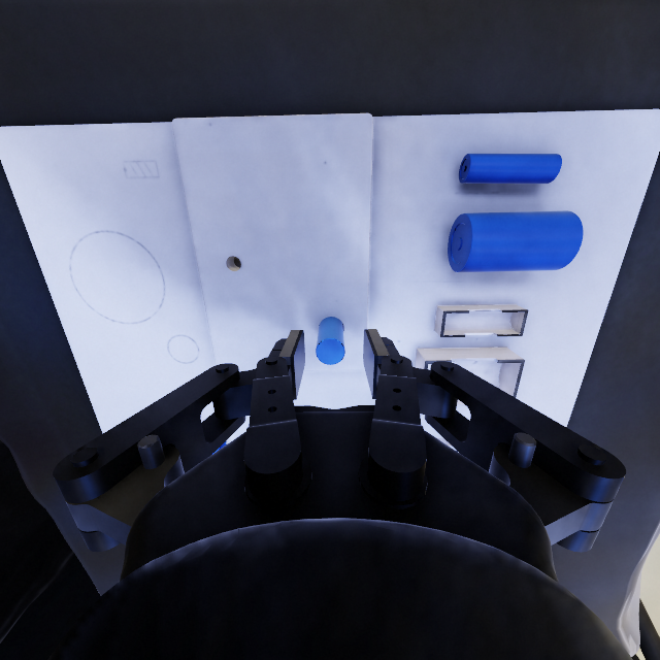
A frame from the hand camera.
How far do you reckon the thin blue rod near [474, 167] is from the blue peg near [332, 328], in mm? ~117 millimetres.
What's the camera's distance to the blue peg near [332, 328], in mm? ~165 millimetres.
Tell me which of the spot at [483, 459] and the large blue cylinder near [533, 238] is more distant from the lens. The large blue cylinder near [533, 238].
